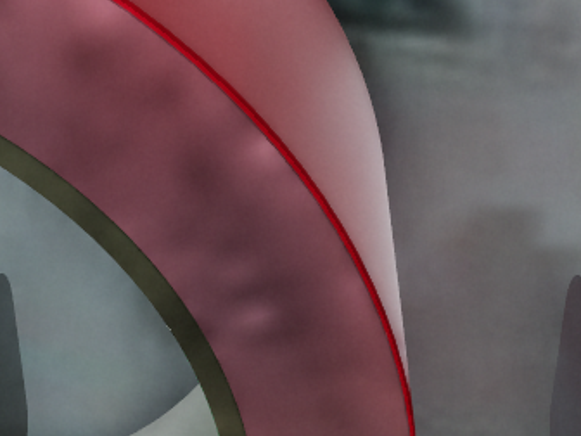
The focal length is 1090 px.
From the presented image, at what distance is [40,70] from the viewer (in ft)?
0.218

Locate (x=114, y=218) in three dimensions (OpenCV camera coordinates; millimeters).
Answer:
(-12, 0, 72)

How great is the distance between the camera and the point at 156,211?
0.234 feet

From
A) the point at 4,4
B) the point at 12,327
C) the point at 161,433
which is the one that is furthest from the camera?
the point at 161,433

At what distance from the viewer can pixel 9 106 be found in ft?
0.223

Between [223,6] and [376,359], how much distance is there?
27mm

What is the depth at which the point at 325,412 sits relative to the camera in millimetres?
79

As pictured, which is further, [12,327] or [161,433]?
[161,433]

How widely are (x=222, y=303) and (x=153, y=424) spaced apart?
0.222ft

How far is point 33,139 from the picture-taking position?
69 millimetres

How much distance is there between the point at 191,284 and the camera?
7.4 cm

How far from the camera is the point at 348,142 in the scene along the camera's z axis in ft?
0.287

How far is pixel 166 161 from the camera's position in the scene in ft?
0.228

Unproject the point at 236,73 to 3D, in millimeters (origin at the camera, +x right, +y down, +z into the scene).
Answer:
(-4, -9, 70)

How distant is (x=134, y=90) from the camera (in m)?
0.067

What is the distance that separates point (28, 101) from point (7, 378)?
1.58 inches

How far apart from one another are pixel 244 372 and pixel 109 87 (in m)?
0.023

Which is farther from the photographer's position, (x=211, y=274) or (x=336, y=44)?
(x=336, y=44)

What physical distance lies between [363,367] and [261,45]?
0.024 m

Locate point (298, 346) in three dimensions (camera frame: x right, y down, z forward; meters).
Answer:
(0.001, 0.009, 0.077)

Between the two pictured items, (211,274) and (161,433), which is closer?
(211,274)

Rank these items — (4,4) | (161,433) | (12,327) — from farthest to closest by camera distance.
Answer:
1. (161,433)
2. (12,327)
3. (4,4)
